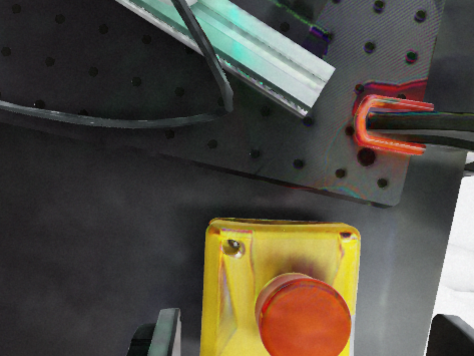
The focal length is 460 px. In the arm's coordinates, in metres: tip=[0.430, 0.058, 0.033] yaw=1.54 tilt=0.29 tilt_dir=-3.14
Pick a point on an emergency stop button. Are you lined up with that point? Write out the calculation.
Emergency stop button: at (261, 299)
Going straight down, the gripper lands at: (292, 315)
Error right in the picture ≈ -0.009 m
Error up in the picture ≈ 0.003 m
Picture right, in the arm's axes = (cos(yaw), sin(yaw)) = (cos(1.54), sin(1.54)) = (0.031, 1.000)
Picture up, in the arm's axes = (-sin(yaw), cos(yaw)) = (-1.000, 0.031)
Move = error right * picture right + error up * picture up = -0.009 * (0.031, 1.000) + 0.003 * (-1.000, 0.031) = (-0.003, -0.009) m
Target = tip + move = (0.430, 0.058) + (-0.003, -0.009) = (0.427, 0.049) m
Distance to move = sqrt((-0.003)^2 + (-0.009)^2) = 0.009 m
Lined up (within 0.02 m)? 0.009 < 0.02, so yes
